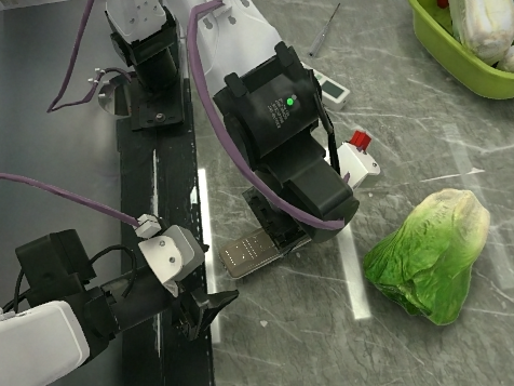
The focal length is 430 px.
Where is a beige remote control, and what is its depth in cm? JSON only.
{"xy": [248, 249], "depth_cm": 58.7}
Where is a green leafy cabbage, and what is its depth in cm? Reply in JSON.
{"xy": [431, 288], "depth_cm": 49.5}
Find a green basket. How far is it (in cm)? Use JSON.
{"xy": [510, 85], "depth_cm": 63.7}
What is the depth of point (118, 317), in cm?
45.1
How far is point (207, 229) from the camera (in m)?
0.635
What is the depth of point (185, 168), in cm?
67.7
